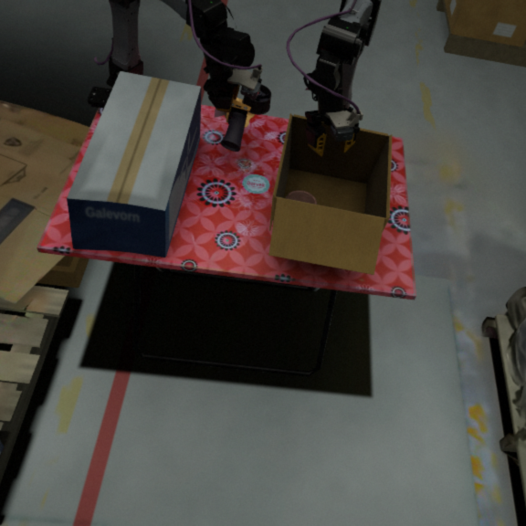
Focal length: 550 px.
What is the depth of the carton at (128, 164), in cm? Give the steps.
Actual span ~ 26.8 cm
Opposite edges: (84, 152), (187, 182)
Span in the image = sqrt((187 - 84)**2 + (182 - 152)**2) = 107 px
Distance from the camera = focal length * actual span / span in the image = 550 * 26.8 / 107 = 137.8 cm
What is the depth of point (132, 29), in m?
1.41
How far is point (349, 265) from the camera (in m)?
1.25
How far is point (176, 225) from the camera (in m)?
1.40
